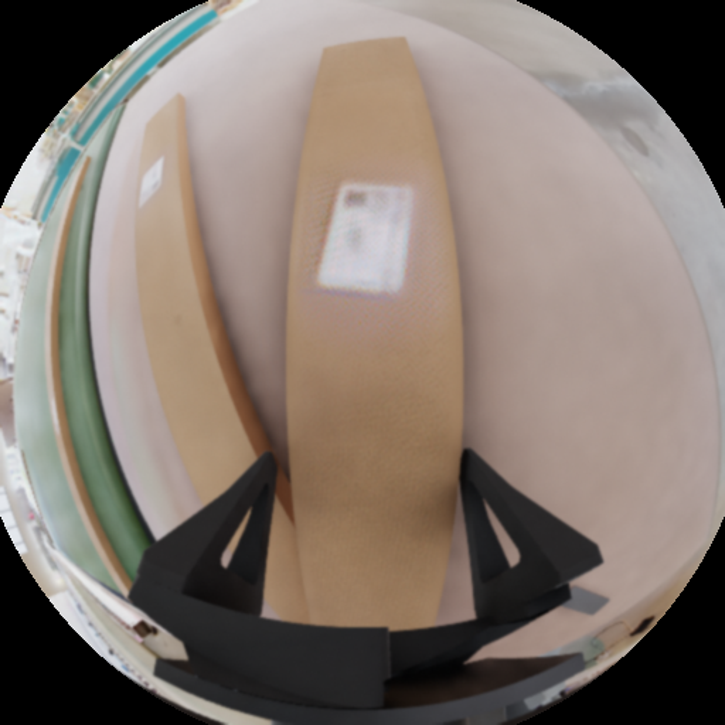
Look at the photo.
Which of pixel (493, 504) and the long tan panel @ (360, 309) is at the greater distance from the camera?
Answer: The long tan panel @ (360, 309)
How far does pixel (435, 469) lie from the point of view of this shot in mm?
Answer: Roughly 111 millimetres
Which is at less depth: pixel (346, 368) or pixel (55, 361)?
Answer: Pixel (346, 368)
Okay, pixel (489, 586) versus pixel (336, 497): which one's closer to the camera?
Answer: Pixel (489, 586)
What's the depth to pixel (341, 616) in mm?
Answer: Roughly 117 millimetres
